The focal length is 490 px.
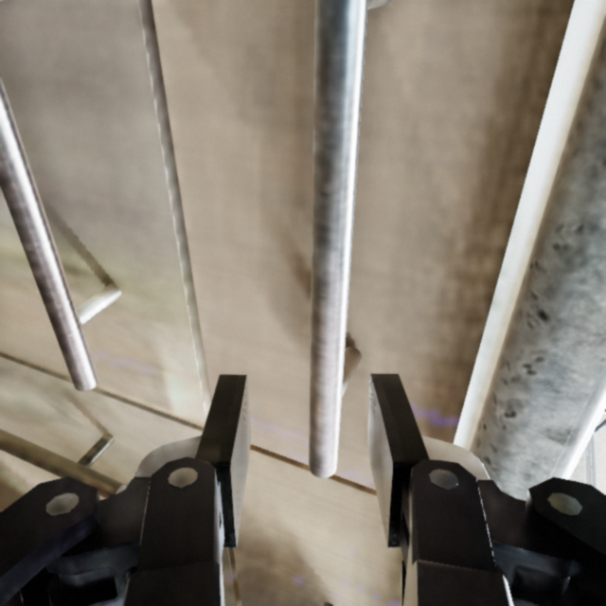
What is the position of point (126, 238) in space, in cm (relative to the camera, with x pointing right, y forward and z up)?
(-8.2, 22.7, 3.0)

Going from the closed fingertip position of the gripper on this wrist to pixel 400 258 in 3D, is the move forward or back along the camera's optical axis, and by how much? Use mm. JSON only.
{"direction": "forward", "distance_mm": 43}

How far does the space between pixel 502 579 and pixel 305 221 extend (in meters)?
0.140

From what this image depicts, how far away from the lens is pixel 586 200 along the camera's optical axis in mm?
106

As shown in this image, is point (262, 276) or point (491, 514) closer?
point (491, 514)

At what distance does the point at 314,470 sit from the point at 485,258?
0.107m

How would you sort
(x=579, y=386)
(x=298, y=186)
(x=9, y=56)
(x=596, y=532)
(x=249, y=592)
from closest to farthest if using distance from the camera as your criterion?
(x=596, y=532), (x=579, y=386), (x=298, y=186), (x=9, y=56), (x=249, y=592)

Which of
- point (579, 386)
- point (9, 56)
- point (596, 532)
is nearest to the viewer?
point (596, 532)

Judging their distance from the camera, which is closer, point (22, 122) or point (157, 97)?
point (157, 97)

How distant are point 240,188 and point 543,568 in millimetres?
152

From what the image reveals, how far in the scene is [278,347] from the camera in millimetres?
226

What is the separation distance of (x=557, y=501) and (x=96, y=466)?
1.218 ft

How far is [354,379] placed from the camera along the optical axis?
0.712 ft

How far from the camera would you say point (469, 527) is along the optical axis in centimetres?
7.6

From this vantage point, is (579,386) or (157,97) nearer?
(579,386)

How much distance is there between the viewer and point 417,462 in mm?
94

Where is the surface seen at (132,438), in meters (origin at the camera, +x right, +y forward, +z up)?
(-0.115, 0.331, -0.091)

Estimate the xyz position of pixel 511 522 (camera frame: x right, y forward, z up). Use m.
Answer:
(0.036, 0.085, -0.038)

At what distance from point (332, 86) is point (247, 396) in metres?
0.079

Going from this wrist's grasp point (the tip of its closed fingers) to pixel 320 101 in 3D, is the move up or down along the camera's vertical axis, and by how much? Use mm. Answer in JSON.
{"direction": "up", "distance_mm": 77}

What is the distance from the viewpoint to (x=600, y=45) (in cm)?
9.7

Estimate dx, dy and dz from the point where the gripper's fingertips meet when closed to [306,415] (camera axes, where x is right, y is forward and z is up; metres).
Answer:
(0.000, 0.110, -0.028)

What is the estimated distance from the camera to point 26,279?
0.914ft

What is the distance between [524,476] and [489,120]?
10.9 cm

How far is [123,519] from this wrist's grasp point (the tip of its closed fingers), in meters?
0.059

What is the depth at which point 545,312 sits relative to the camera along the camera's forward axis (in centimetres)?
12.4

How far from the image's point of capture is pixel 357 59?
0.372 feet
